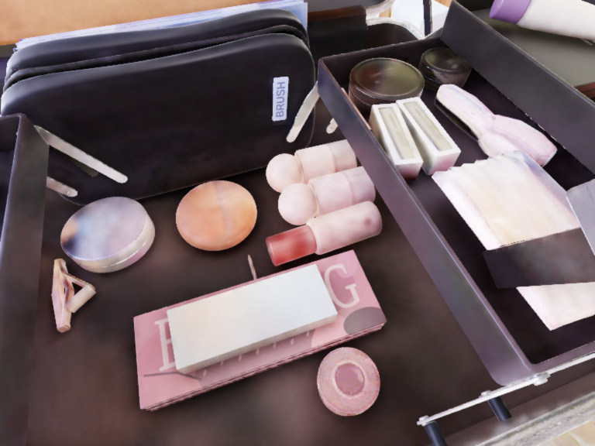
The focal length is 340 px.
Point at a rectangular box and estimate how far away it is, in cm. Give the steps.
Position in the image: (212, 342)
Opposite edges: (172, 343), (327, 291)
Span in pixels = √((327 − 172)² + (343 − 291)²) = 163 px
True span ≈ 11.4 cm
Depth = focal length × true span ÷ span in pixels = 340 × 11.4 ÷ 163 = 23.8 cm
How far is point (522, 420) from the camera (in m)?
0.17
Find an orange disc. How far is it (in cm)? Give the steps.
Position in the image: (229, 208)
Opposite edges: (176, 225), (255, 205)
Span in pixels = √((255 − 176)² + (225 − 205)²) = 81 px
True span ≈ 7.6 cm
Depth = focal length × true span ÷ span in pixels = 340 × 7.6 ÷ 81 = 31.9 cm
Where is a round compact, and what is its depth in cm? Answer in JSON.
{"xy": [95, 231], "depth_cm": 30.1}
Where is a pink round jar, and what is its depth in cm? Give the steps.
Position in the image: (338, 379)
Opposite edges: (317, 381), (379, 381)
Span in pixels = 379 − 317 = 62 px
True span ≈ 4.2 cm
Depth = focal length × true span ÷ span in pixels = 340 × 4.2 ÷ 62 = 23.0 cm
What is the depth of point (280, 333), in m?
0.23
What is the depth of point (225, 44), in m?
0.28
